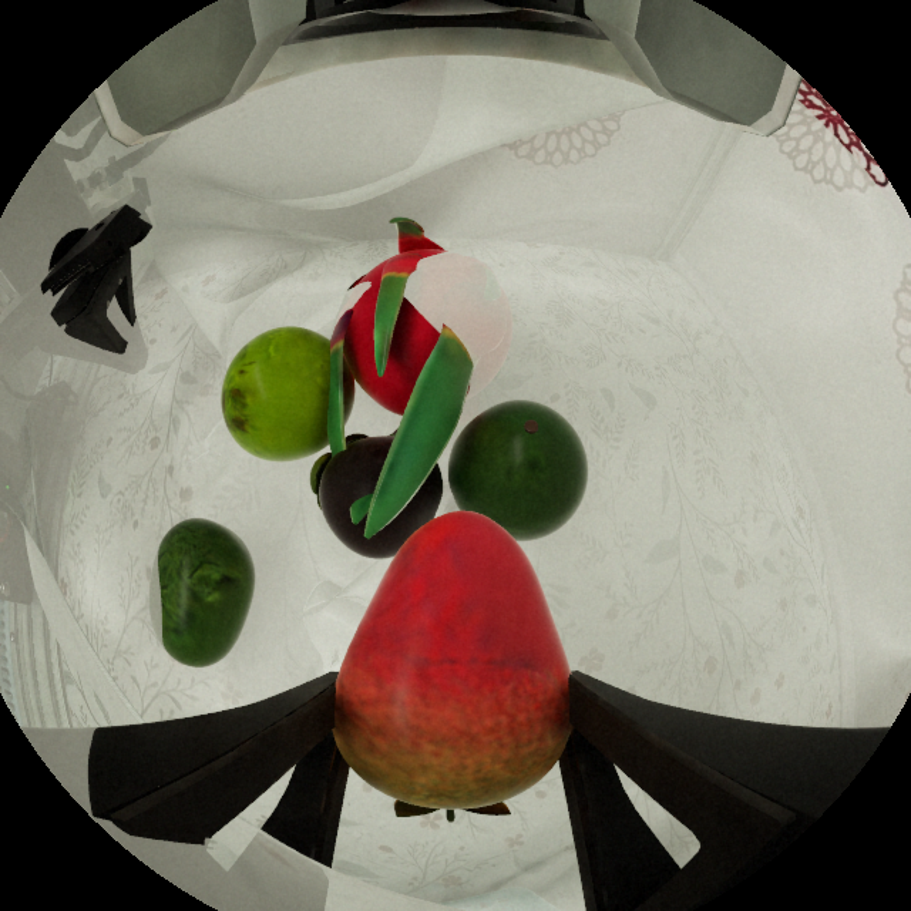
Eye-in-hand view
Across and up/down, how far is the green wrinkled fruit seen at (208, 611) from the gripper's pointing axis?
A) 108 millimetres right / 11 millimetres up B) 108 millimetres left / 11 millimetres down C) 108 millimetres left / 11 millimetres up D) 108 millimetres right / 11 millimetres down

B)

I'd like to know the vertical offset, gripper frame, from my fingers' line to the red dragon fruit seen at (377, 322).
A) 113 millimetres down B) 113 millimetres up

B)

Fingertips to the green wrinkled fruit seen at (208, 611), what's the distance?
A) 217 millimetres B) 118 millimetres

B)

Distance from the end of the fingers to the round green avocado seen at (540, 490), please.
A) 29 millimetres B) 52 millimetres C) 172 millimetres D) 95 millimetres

D)

